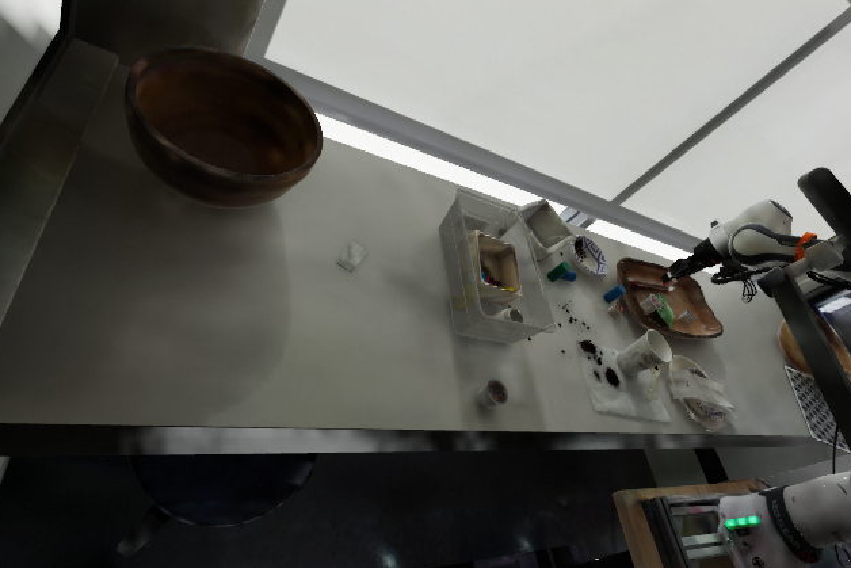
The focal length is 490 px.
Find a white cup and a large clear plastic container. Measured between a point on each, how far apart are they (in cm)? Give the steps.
White cup: pixel (644, 355), depth ~ 119.3 cm
Large clear plastic container: pixel (457, 217), depth ~ 107.5 cm
Difference in the image plane ~ 56.8 cm
Depth difference = 119.3 - 107.5 = 11.8 cm
Total distance = sqrt(difference in the image plane**2 + depth difference**2) = sqrt(56.8**2 + 11.8**2) = 58.0 cm
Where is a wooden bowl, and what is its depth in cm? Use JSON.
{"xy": [248, 159], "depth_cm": 91.7}
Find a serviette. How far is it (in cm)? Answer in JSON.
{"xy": [609, 400], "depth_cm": 115.0}
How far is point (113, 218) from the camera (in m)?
0.730
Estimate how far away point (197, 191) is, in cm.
73.8
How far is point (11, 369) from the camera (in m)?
0.562
